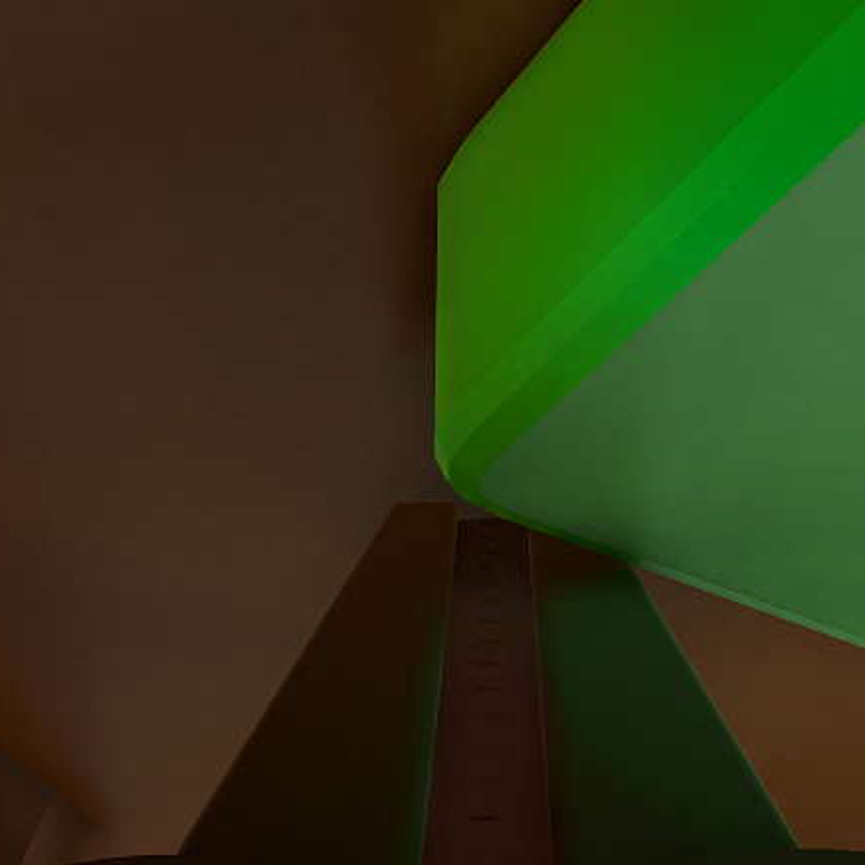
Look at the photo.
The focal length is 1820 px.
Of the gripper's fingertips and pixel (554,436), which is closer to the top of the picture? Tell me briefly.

Pixel (554,436) is nearer the top of the picture than the gripper's fingertips.

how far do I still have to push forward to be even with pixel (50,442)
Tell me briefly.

Estimated 0.01 m.

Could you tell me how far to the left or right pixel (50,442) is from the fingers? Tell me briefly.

Roughly 0.03 m to the left.

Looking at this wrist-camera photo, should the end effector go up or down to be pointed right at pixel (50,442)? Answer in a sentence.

Go up to aim at pixel (50,442).

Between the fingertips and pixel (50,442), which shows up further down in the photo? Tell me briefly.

The fingertips are further down in the photo.

